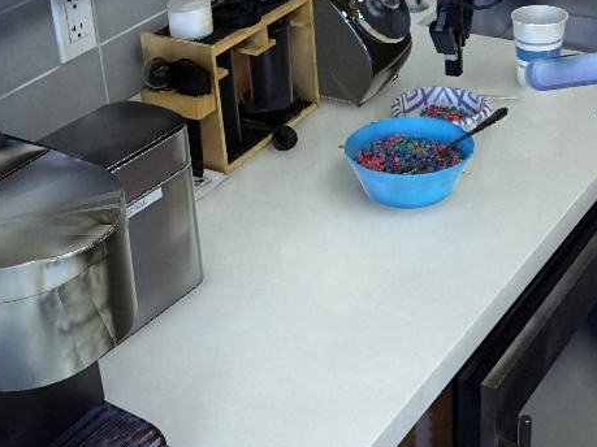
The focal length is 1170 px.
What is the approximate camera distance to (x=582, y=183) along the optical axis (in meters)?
1.584

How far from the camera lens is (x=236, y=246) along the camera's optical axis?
150.1cm

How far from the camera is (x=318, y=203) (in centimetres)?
158.3

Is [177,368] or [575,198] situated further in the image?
[575,198]

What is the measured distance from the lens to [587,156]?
165.0 cm

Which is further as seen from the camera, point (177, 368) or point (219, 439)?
point (177, 368)

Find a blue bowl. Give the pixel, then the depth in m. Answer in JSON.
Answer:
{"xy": [376, 187], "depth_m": 1.539}

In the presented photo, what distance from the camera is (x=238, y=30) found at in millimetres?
1639

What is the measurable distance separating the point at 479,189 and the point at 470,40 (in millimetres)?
533

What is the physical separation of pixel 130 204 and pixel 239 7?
51.8 cm

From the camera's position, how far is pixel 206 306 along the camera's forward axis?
4.558ft

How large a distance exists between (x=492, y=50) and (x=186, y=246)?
0.838m

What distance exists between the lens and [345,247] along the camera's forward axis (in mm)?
1482

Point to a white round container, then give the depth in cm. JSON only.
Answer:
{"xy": [190, 14], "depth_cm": 159.3}

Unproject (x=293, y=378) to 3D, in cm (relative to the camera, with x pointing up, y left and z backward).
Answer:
(-16.7, 0.6, -126.1)

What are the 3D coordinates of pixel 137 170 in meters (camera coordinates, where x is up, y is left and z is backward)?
(0.058, 0.177, -1.277)

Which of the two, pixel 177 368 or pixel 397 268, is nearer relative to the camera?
pixel 177 368

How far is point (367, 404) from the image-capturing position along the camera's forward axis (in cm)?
121.6

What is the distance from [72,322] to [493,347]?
61.1cm
